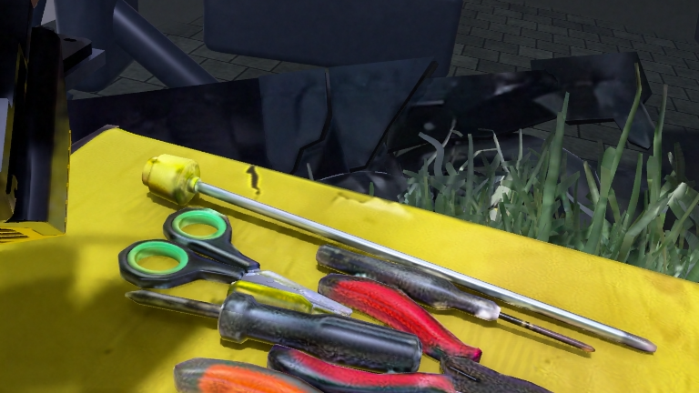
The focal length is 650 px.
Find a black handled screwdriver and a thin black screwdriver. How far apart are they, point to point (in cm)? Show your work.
Black handled screwdriver: pixel (355, 348), depth ≈ 28.6 cm
Thin black screwdriver: pixel (349, 263), depth ≈ 34.5 cm
Offset across the image ≈ 3.1 cm
Depth offset = 34.5 - 28.6 = 5.9 cm
Total distance = √(offset across the image² + depth offset²) = √(3.1² + 5.9²) = 6.7 cm
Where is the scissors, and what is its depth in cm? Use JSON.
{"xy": [191, 268], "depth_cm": 33.4}
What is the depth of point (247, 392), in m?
0.263
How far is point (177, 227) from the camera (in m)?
0.362
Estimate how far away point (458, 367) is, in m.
0.294
